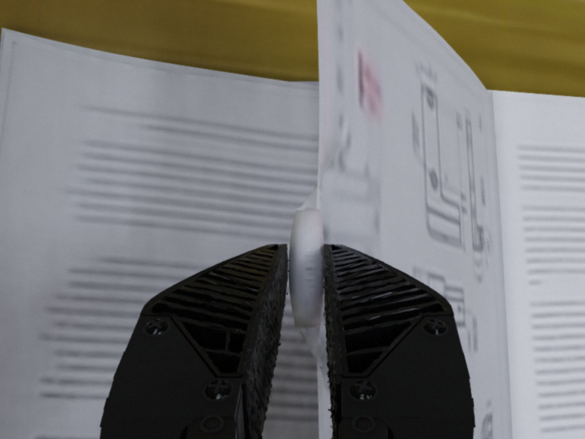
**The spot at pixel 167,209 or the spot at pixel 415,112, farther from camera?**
the spot at pixel 167,209

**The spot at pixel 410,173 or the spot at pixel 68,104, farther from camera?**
the spot at pixel 68,104

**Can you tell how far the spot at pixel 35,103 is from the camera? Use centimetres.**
31.7 cm

